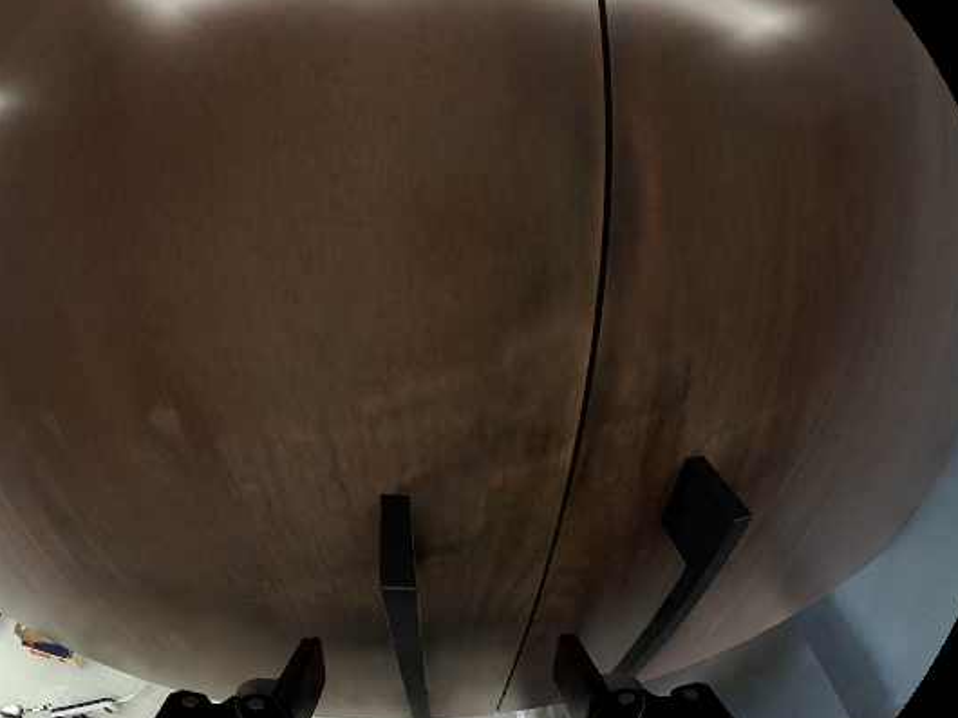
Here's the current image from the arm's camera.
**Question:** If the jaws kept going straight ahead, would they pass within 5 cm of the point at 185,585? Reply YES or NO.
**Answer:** NO

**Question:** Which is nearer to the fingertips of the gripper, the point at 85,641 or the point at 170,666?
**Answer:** The point at 170,666

